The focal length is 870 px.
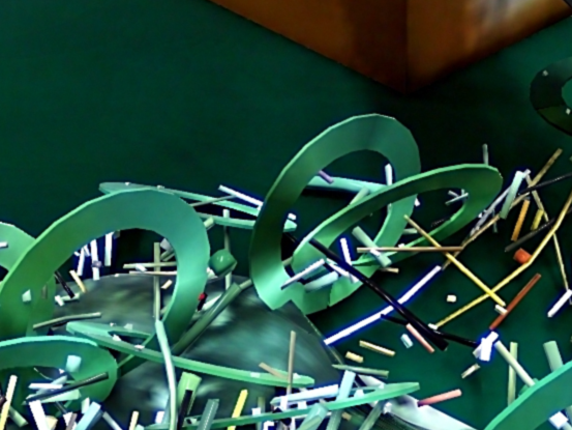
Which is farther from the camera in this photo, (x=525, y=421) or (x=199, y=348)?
(x=199, y=348)

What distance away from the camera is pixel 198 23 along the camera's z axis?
468 mm

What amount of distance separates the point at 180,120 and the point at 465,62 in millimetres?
136

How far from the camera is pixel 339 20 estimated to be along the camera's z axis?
1.320 ft

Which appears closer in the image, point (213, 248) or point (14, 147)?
point (213, 248)

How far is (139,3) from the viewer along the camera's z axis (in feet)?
1.625

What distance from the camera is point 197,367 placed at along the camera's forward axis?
20.0cm

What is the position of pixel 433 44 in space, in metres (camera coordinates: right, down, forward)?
(0.066, -0.076, 0.383)

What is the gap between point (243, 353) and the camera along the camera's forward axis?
24.6 cm

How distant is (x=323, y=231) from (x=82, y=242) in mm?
66

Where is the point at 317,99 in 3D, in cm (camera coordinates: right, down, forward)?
(1.4, -5.2, 39.1)

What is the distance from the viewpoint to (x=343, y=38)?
1.332ft

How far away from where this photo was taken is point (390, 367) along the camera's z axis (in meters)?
0.258

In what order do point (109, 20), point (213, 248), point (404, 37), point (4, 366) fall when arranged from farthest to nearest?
1. point (109, 20)
2. point (404, 37)
3. point (213, 248)
4. point (4, 366)

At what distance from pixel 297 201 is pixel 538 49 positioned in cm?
16.5

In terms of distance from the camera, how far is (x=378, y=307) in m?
0.279

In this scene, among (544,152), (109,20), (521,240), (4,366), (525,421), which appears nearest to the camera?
(525,421)

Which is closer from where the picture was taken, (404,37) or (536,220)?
(536,220)

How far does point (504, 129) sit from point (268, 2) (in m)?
0.149

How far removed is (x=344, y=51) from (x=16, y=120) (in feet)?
0.509

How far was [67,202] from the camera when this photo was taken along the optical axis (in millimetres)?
339

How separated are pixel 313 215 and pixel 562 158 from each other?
10.3cm

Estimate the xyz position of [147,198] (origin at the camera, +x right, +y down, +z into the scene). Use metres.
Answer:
(-0.034, -0.004, 0.214)
